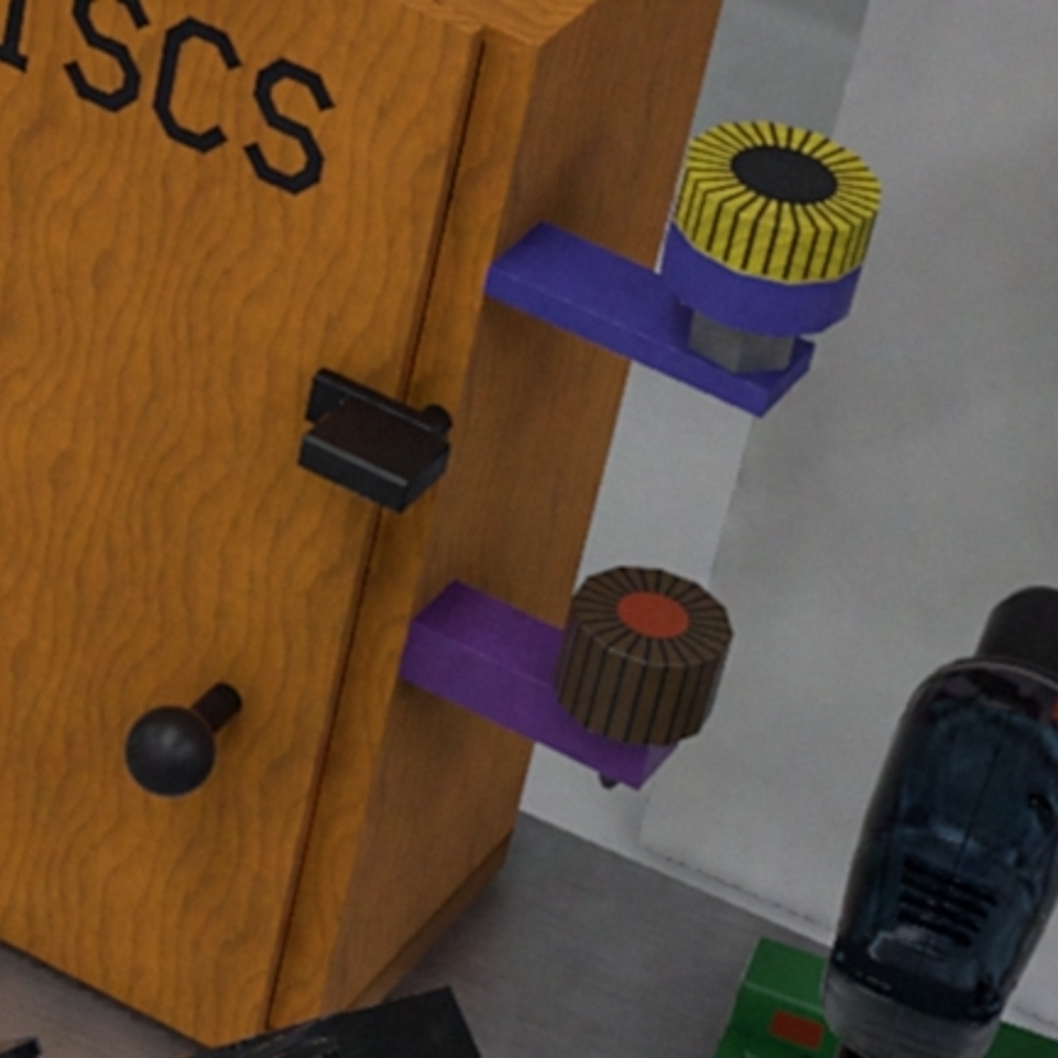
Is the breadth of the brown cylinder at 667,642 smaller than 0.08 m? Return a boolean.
True
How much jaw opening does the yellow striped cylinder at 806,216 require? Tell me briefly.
0.05 m
